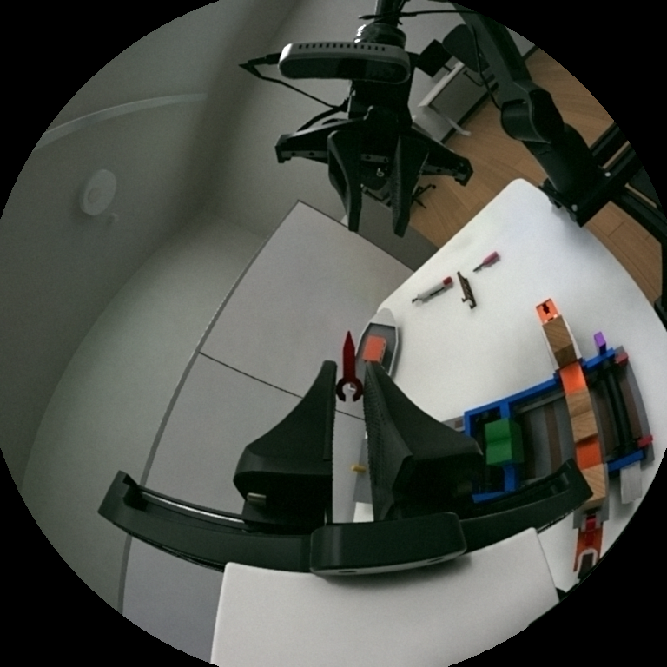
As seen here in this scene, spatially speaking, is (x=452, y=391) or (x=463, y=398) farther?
(x=452, y=391)

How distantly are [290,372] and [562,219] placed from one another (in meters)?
0.65

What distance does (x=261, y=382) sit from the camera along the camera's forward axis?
50.8 cm

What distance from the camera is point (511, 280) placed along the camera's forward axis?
340mm

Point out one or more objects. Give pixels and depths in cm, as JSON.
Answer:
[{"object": "green block", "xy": [502, 439], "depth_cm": 18.6}, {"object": "red clip", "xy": [346, 370], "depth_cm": 11.5}]

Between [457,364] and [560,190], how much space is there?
1.182 ft

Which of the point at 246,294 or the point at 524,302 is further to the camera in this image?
the point at 246,294

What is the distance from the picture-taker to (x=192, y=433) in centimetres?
37.7

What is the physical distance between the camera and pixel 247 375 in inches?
19.71

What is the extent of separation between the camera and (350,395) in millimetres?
610

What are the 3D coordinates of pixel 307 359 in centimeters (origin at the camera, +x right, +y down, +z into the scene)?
(-6.6, 6.4, 60.0)

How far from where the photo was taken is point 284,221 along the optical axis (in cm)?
84.9

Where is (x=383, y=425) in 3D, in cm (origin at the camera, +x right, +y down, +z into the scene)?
(1.6, 2.9, 7.1)

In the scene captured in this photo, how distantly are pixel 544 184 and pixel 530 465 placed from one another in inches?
17.59

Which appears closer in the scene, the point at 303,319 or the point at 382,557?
the point at 382,557

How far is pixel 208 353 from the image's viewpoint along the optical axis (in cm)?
47.4

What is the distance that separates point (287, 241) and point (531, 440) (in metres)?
0.84

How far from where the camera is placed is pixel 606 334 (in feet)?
0.52
